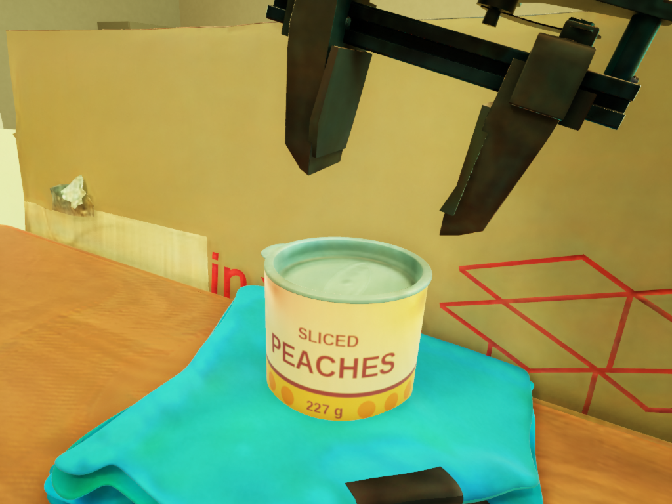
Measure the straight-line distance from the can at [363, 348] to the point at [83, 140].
0.298 metres.
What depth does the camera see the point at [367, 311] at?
0.151 metres.
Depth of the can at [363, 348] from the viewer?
0.156 metres.
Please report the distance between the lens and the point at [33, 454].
0.170 metres.
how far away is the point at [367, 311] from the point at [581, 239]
0.108 metres.
